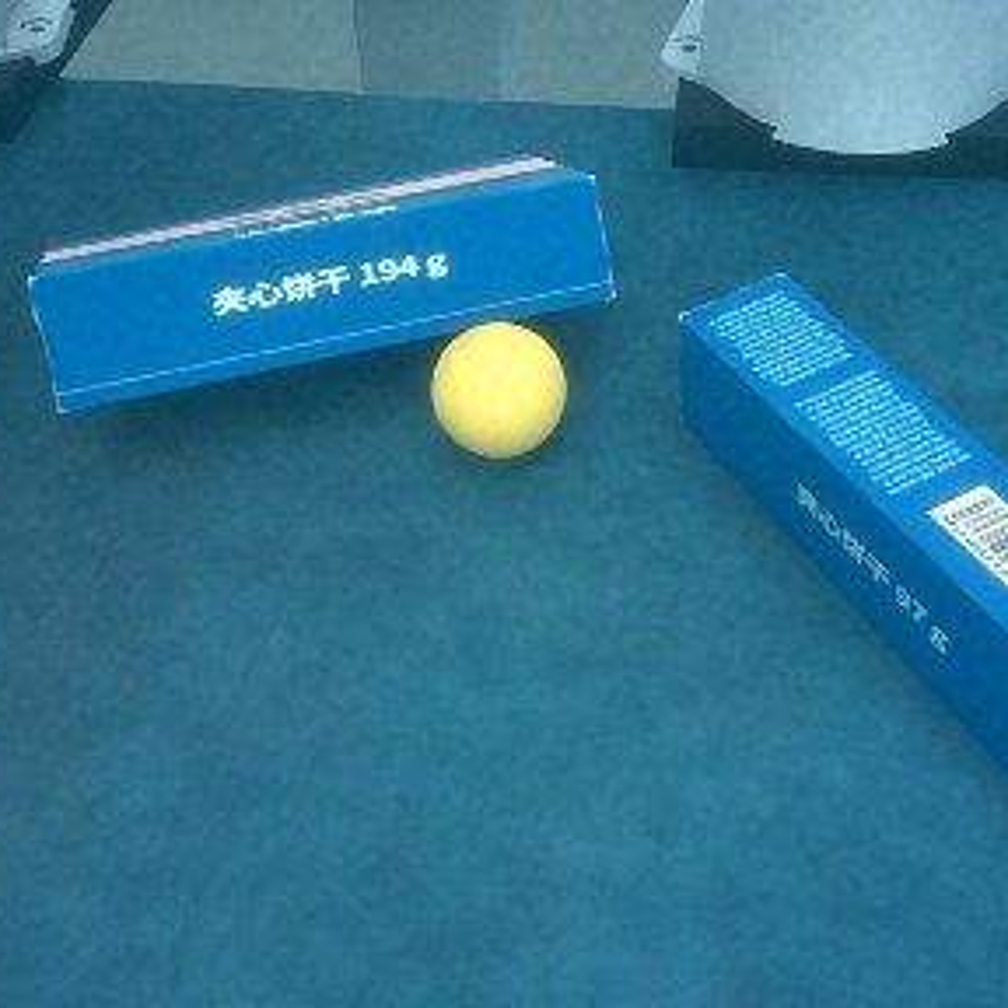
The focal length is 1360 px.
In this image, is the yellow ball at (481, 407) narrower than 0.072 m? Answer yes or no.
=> Yes
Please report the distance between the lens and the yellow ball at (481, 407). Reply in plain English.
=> The yellow ball at (481, 407) sits about 0.48 m away.
